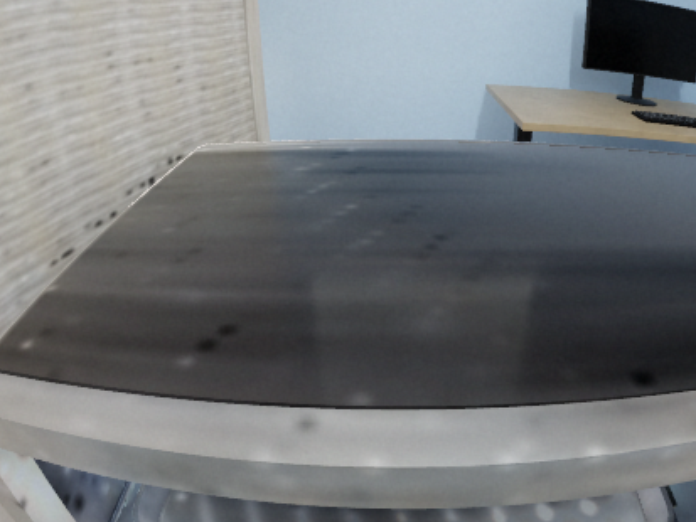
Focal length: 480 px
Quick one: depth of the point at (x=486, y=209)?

Around 22.1 centimetres.

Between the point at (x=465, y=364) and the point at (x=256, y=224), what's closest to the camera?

The point at (x=465, y=364).

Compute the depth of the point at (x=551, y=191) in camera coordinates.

Around 23.9 centimetres.

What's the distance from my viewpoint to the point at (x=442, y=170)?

Around 27.0 centimetres.

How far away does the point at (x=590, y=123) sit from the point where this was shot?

Around 143.2 centimetres.

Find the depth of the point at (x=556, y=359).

Around 13.0 centimetres.

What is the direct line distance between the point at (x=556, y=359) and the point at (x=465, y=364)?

Around 2.7 centimetres.

